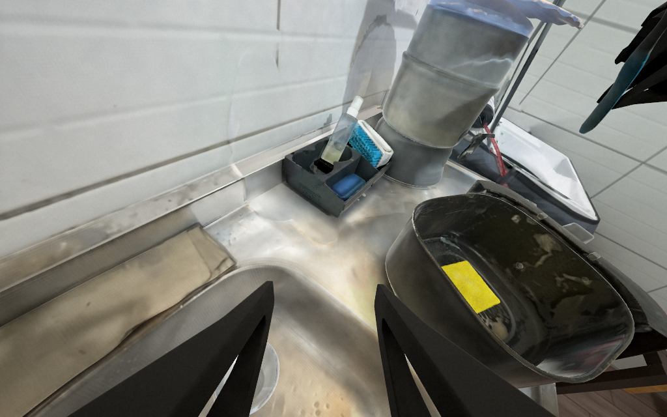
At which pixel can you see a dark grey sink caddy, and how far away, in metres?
(312, 171), 0.498 metres

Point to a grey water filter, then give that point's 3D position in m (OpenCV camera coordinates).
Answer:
(413, 122), at (0.175, -0.188, 0.484)

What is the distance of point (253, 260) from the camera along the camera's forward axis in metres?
0.329

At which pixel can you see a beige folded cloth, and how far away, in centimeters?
(76, 330), 22.7 centimeters

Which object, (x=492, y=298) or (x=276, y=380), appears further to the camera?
(x=492, y=298)

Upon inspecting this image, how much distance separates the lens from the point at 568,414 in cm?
114.4

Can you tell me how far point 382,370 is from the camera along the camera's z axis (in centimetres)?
31.8

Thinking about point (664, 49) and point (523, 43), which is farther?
point (523, 43)

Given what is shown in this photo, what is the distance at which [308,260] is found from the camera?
0.352m

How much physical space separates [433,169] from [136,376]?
1.976ft

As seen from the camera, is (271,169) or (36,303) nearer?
(36,303)

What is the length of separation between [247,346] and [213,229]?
0.306 metres

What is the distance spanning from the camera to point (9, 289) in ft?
0.653

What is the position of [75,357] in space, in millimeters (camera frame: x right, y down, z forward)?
(-250, 144, 214)

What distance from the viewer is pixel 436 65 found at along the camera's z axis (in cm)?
41.6

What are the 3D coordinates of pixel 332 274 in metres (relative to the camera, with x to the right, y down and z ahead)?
(-0.002, 0.103, 0.345)

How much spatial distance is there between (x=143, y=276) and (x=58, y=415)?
0.422 ft

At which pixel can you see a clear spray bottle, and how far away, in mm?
(337, 150), 482 mm

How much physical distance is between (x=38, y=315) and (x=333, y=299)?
12.37 inches

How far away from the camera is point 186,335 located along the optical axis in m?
0.295

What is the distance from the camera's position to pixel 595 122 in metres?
0.272
